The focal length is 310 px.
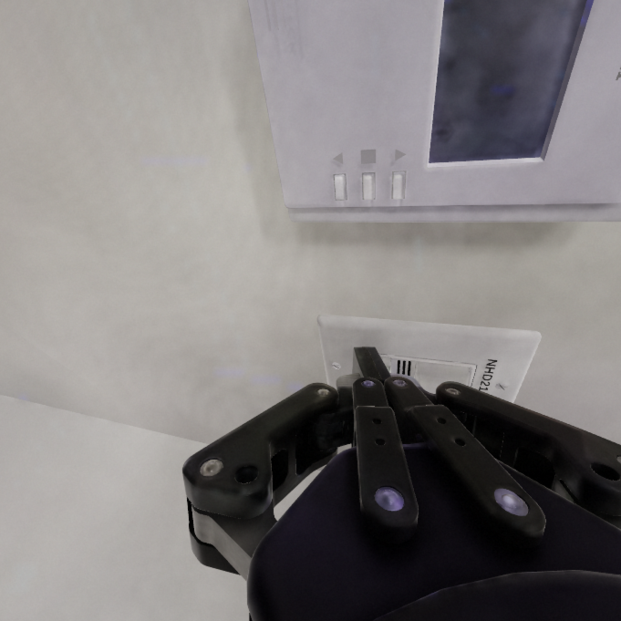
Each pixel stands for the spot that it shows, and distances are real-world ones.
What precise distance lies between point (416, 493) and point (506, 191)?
93mm

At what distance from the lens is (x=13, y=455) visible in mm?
399

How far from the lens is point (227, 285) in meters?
0.197

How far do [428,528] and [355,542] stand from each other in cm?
1.6

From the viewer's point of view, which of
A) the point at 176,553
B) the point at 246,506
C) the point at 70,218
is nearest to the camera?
the point at 246,506

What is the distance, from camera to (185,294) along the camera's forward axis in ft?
0.703

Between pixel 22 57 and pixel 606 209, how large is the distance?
0.794 ft

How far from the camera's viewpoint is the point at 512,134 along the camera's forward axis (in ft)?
0.301

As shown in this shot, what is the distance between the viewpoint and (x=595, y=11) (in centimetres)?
7.1

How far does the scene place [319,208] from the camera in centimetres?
12.4

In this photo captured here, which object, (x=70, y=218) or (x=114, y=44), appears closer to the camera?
(x=114, y=44)

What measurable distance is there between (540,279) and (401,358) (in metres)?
0.080

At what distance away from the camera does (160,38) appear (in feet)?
0.393

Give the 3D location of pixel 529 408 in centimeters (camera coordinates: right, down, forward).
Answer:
(13.4, 5.9, 19.3)

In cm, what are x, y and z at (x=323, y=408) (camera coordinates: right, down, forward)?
(0.4, 3.4, 11.1)

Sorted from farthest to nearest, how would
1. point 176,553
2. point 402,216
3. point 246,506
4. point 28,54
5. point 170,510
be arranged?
point 170,510 > point 176,553 > point 28,54 > point 402,216 > point 246,506

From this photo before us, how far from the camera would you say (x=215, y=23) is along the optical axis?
11.2cm

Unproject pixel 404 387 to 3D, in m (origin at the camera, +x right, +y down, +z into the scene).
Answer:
(0.036, 0.029, 0.120)

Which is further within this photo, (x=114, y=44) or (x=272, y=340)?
(x=272, y=340)

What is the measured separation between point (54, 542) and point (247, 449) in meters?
0.380

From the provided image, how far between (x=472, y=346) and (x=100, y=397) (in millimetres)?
403

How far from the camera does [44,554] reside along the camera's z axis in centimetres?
31.0

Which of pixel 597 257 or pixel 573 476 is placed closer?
pixel 573 476
